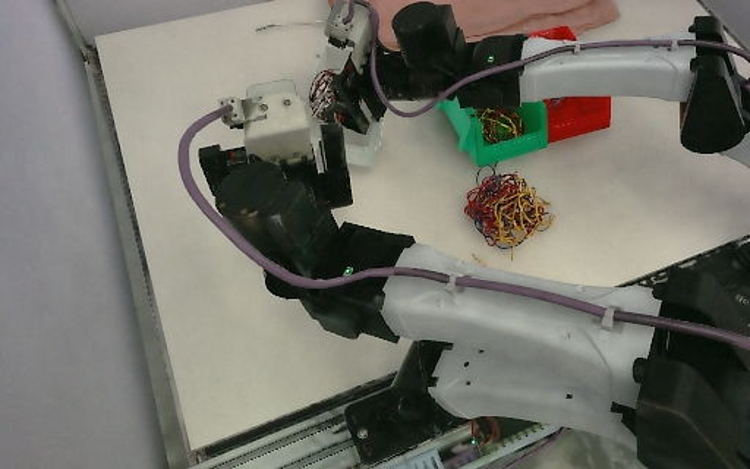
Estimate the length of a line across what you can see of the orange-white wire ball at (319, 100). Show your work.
Physical size ~ 7.2 cm
Edges: (316, 120), (326, 70)
Apparent size = sqrt((326 - 316)**2 + (120 - 70)**2) = 51 px
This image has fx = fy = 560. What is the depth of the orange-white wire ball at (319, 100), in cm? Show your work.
Depth = focal length * physical size / apparent size = 560 * 7.2 / 51 = 79.1 cm
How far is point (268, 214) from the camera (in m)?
0.396
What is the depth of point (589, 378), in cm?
34.7
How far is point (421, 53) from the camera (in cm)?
64.6
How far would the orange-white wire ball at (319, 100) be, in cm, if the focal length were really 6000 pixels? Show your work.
Depth = focal length * physical size / apparent size = 6000 * 7.2 / 51 = 847.1 cm
